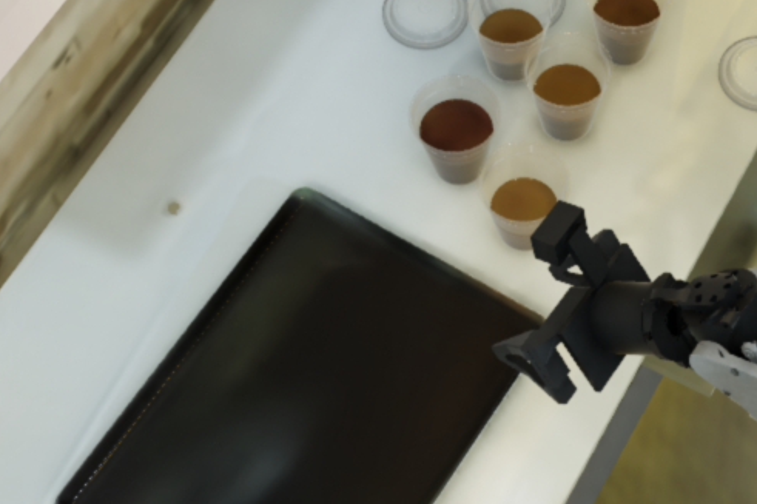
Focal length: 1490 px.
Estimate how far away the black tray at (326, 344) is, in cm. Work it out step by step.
Real size ≈ 30.4 cm
Edges: (180, 336), (433, 503)
Apparent size = √((433 - 180)² + (503 - 336)²) = 303 px
Depth = focal length × real size / apparent size = 1490 × 30.4 / 303 = 149.5 cm
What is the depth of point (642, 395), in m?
2.176
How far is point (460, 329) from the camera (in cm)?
147.4
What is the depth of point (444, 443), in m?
1.427
